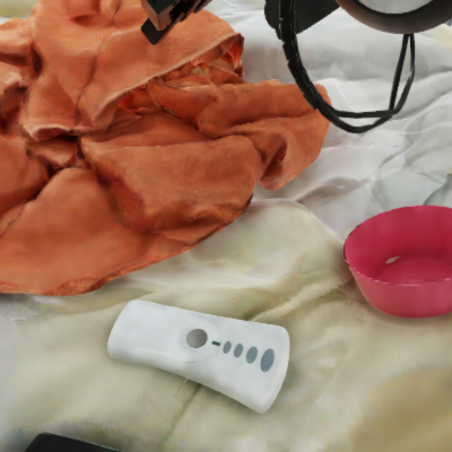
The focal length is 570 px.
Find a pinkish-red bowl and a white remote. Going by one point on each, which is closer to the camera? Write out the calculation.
Pinkish-red bowl: pixel (434, 240), depth ≈ 52.8 cm
White remote: pixel (237, 346), depth ≈ 39.9 cm
Compare the depths: 39.9 < 52.8
Closer to the camera: white remote
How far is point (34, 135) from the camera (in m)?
0.532
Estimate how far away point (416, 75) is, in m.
0.778
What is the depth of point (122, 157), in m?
0.512
